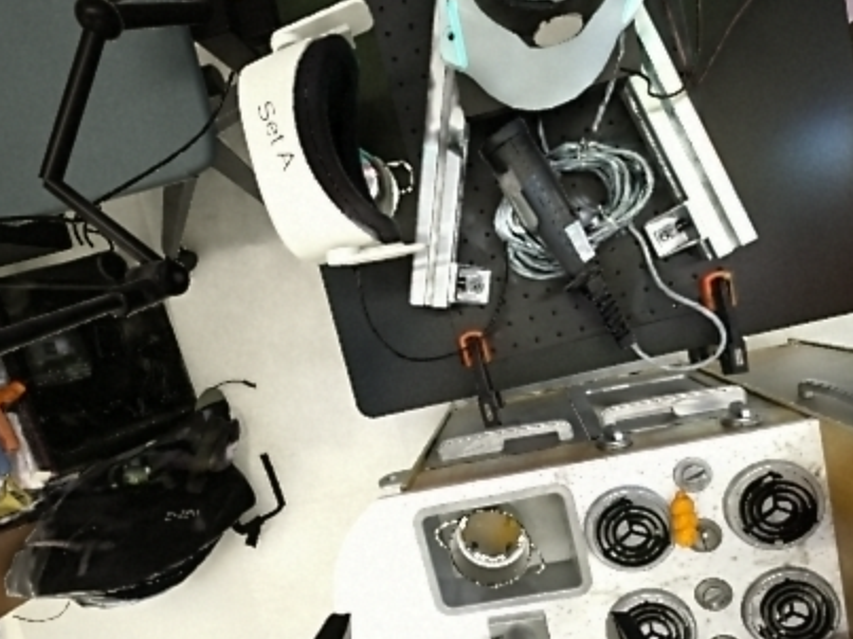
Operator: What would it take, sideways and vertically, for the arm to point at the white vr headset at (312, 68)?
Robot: left 12.9cm, up 32.9cm
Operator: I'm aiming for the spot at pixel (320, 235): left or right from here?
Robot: left
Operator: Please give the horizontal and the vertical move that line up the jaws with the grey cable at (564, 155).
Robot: right 8.9cm, up 31.1cm
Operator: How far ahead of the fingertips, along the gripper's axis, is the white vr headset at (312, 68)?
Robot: about 18.5cm
